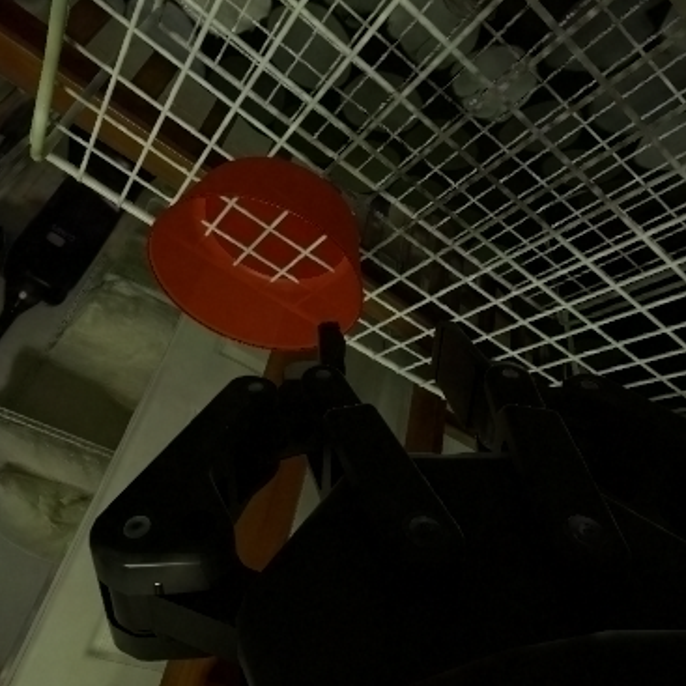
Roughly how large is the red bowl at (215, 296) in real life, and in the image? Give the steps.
True size ≈ 11.6 cm
Opposite edges: (147, 254), (360, 254)
Apparent size = 360 - 147 = 213 px
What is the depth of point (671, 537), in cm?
7.6
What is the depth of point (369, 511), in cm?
7.6
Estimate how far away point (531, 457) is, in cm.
8.6
